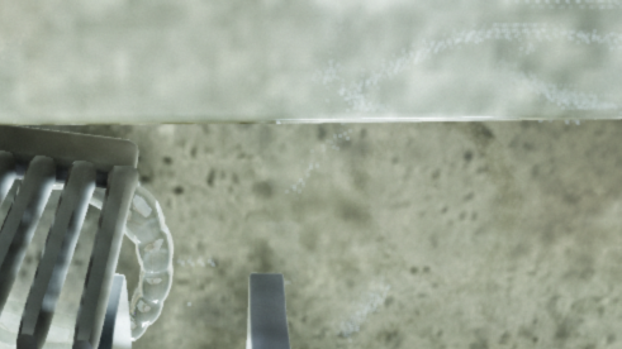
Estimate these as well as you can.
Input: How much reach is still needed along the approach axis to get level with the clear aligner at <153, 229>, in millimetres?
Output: 6 millimetres
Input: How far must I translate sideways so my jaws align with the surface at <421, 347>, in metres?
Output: 0.06 metres to the right
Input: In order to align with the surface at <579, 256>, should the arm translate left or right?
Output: right
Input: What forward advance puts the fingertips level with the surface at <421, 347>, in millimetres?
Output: 9 millimetres
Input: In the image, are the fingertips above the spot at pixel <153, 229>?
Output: no
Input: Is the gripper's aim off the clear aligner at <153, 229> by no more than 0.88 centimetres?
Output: no
